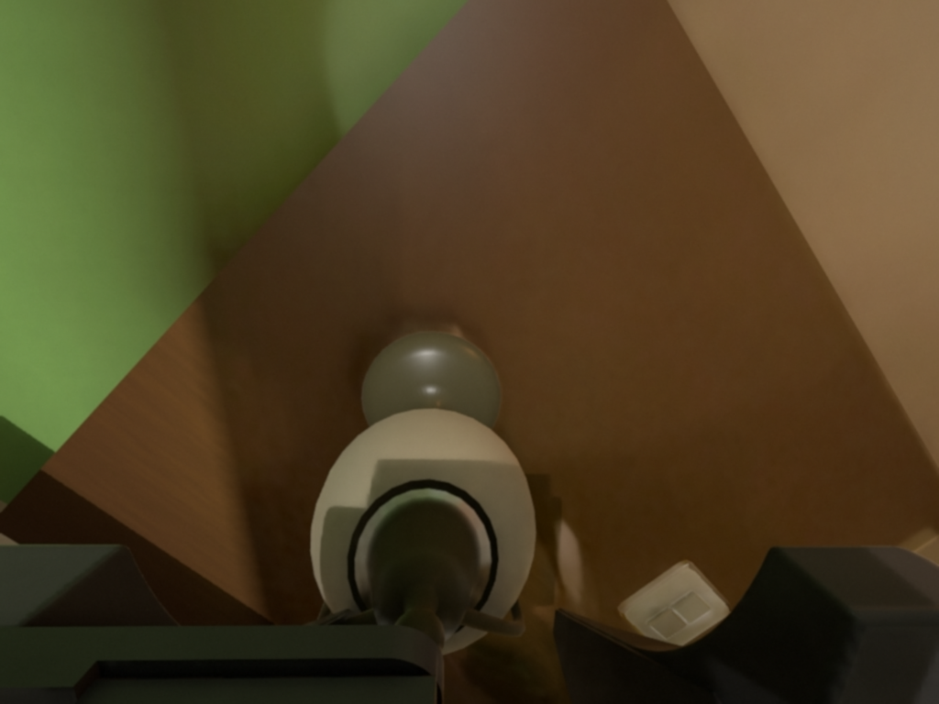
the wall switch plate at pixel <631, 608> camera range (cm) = 35.4
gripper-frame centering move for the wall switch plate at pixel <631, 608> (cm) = right 16.5, down 19.7
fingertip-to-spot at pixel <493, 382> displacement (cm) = right 2.7, up 3.9, forward 15.4
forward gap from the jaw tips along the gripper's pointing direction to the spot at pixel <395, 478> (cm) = 1.8
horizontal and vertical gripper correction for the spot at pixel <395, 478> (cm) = left 2.2, up 4.7
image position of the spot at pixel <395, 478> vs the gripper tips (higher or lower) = higher
